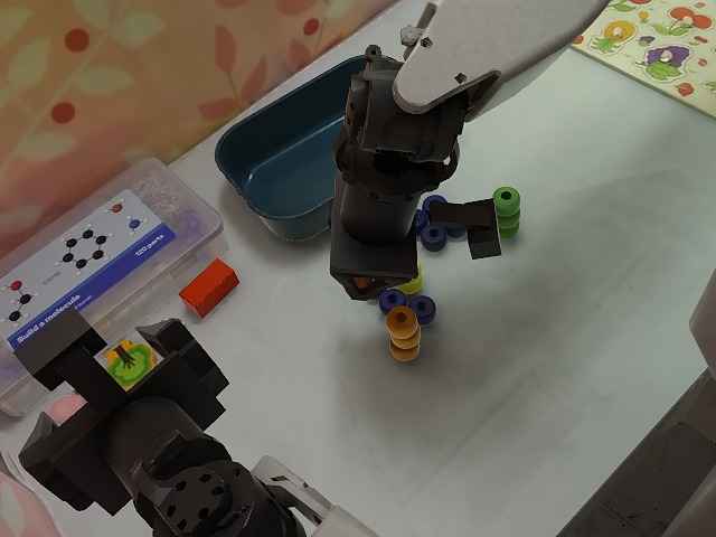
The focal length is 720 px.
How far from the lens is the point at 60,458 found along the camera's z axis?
1.487 feet

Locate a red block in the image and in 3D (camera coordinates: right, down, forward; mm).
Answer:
(201, 300), at (-158, 32, 733)

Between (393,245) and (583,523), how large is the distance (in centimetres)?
70.6

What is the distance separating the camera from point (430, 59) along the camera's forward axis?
0.434 m

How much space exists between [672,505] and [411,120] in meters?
0.866

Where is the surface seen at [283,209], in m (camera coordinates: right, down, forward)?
(-0.083, -0.066, 0.810)

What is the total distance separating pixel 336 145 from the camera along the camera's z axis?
488 millimetres

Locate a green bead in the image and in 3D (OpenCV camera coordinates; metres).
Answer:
(507, 207), at (0.147, -0.060, 0.711)

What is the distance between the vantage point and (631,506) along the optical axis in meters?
1.069

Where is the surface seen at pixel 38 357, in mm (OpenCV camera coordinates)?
(-185, 52, 420)

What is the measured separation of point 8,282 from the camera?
0.747m

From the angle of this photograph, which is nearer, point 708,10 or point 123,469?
point 123,469

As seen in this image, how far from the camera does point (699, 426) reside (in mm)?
1357

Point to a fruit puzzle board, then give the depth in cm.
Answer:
(689, 92), 82.8 cm

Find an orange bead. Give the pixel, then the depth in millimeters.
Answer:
(399, 320), 670 millimeters

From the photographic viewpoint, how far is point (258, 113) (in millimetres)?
818

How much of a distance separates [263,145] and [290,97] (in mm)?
64

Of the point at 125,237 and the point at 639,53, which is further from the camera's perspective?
the point at 639,53

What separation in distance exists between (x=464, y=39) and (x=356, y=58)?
0.427 metres

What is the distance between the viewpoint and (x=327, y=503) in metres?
0.390

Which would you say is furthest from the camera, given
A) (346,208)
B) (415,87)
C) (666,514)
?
(666,514)
